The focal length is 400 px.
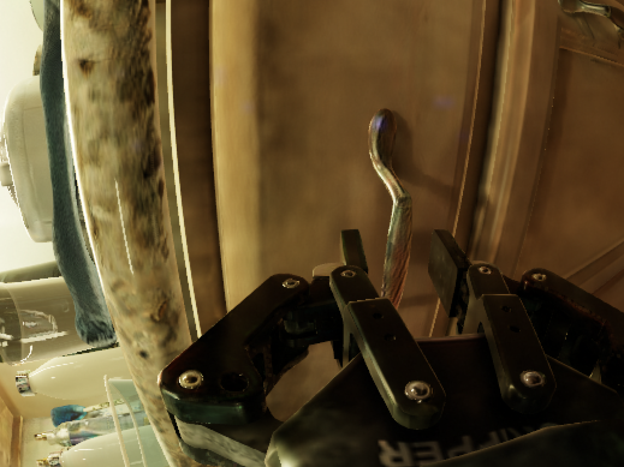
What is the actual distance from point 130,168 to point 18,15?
2.320 feet

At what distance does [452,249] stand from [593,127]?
23.9 centimetres

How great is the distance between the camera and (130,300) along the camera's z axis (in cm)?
13.0

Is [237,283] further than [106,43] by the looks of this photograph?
Yes

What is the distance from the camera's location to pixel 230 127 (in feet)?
0.47

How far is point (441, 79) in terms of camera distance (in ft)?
0.57

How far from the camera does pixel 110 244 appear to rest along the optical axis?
11.9cm

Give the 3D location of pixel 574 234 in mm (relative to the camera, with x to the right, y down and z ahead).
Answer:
(249, 5, 325)

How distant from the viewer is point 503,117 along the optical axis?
0.21 metres

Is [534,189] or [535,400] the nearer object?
[535,400]

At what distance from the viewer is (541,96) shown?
8.13 inches

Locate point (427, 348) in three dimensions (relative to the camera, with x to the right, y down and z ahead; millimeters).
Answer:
(29, 29, 94)

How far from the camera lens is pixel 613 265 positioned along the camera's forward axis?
41.3cm

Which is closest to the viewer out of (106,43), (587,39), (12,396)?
(106,43)

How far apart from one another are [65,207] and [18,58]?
0.57 m

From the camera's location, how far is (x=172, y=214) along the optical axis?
80.6 centimetres

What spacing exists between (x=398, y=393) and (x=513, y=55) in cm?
20.4
